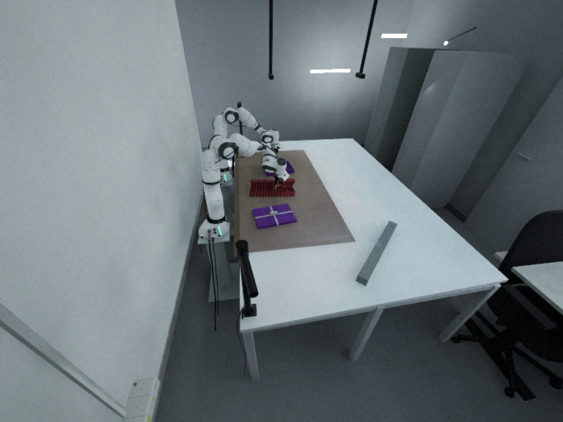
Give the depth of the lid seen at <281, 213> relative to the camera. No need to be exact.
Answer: 6 ft
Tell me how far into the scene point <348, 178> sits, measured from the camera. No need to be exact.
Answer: 7 ft
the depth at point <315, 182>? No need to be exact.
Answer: 7 ft
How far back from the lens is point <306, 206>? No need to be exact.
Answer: 6 ft
